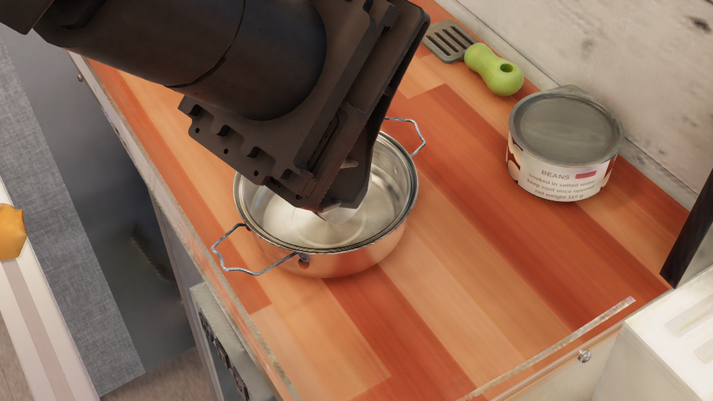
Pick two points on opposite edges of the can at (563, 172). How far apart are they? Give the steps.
Actual size ≈ 5.7 cm
Opposite edges: (506, 160), (606, 182)
Apparent size = √((606 − 506)² + (182 − 160)²) = 102 px
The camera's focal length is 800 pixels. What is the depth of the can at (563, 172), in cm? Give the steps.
Depth = focal length × actual size / apparent size = 800 × 5.7 / 102 = 44.7 cm
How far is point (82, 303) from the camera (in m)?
0.86
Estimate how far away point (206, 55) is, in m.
0.28
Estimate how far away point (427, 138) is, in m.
0.49
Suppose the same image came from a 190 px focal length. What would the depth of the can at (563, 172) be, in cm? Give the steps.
Depth = focal length × actual size / apparent size = 190 × 5.7 / 102 = 10.6 cm
